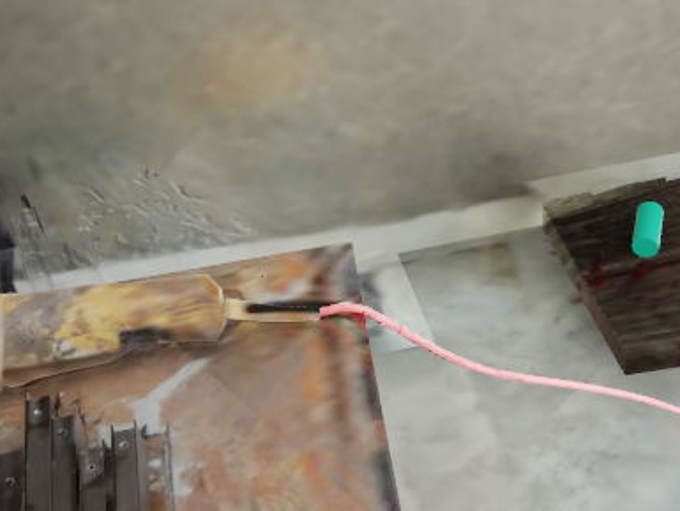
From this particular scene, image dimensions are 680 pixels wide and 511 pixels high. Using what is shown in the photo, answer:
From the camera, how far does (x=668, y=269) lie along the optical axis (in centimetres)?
197.5

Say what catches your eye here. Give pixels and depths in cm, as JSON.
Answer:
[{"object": "long metal bar", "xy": [68, 497], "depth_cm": 88.4}]

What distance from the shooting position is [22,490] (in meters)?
0.895

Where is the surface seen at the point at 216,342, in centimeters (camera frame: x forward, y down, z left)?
(102.3, 7.0, 10.0)

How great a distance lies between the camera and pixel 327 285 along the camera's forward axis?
1051 mm

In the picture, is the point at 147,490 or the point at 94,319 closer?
the point at 147,490

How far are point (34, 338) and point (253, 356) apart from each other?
0.171 metres

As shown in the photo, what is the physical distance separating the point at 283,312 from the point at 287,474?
5.79 inches

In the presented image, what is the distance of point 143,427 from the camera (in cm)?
97.0

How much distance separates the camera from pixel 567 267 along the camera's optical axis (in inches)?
80.61

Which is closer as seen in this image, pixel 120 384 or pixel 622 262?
pixel 120 384

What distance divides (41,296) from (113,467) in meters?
0.172

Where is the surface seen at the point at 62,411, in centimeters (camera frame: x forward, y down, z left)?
(99.3, 12.2, 21.8)

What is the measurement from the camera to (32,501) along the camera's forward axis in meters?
0.887

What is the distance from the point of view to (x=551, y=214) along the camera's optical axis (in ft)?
6.847

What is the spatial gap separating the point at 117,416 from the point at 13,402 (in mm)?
92

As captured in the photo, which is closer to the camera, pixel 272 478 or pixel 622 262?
pixel 272 478

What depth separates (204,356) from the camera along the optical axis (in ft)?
3.326
